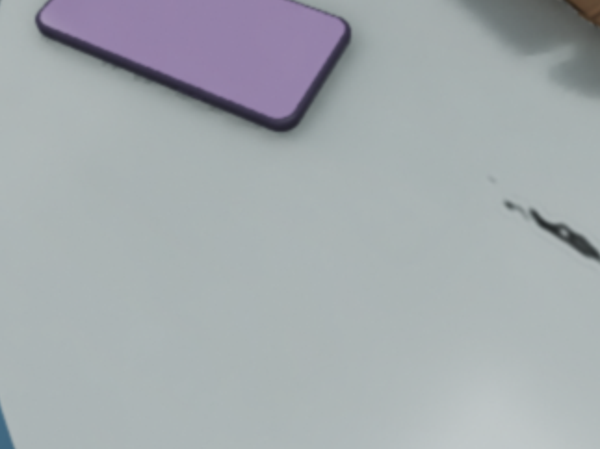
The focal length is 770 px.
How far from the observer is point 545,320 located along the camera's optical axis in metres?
0.302

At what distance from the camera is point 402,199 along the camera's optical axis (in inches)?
12.93

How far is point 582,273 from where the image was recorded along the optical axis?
1.015 feet

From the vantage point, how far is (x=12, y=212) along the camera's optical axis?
0.334m

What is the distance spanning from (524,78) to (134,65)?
184 mm

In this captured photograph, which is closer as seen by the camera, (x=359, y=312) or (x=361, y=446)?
(x=361, y=446)

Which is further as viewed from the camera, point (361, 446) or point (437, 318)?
point (437, 318)

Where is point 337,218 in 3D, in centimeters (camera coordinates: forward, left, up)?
(32.6, -1.6, 0.3)

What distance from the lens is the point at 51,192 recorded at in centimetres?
33.8

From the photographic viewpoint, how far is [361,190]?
33.1cm

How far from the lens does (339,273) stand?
1.031ft

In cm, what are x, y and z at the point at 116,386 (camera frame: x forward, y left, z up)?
(29.8, 6.9, -6.0)

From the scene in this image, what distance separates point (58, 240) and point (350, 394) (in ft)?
0.449

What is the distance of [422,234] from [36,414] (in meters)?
0.164

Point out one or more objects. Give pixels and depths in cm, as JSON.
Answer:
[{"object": "phone", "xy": [290, 43], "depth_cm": 35.9}]

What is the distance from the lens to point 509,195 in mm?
327

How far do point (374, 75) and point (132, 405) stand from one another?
0.181 metres
